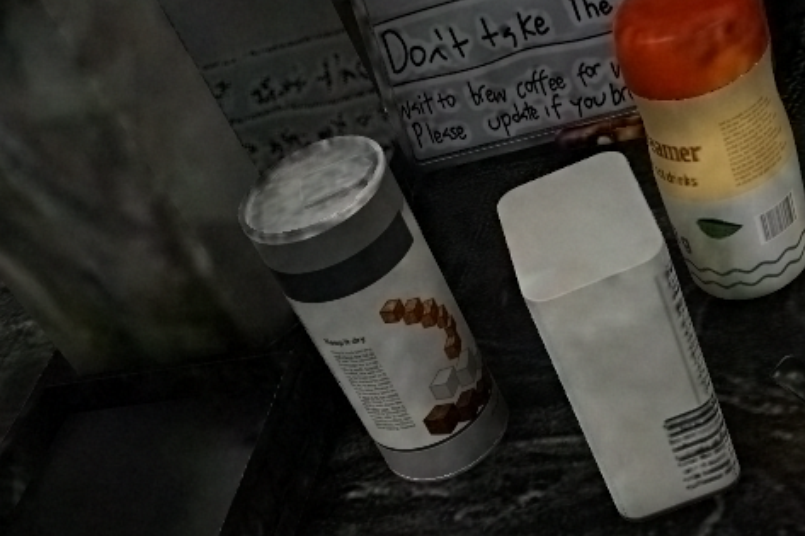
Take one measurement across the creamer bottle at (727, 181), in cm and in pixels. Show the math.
Physical size ≈ 7.3 cm
Edge pixels: (662, 200), (798, 161)
Size in the image = √((798 − 662)² + (200 − 161)²) = 141 px
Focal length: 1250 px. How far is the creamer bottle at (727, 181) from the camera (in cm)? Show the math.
Distance = focal length × physical size / size in the image = 1250 × 7.3 / 141 = 64.7 cm
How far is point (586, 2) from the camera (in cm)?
83.4
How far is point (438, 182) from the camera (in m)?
0.914
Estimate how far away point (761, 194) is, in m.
0.649
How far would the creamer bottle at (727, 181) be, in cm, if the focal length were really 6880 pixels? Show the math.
Distance = focal length × physical size / size in the image = 6880 × 7.3 / 141 = 356.2 cm
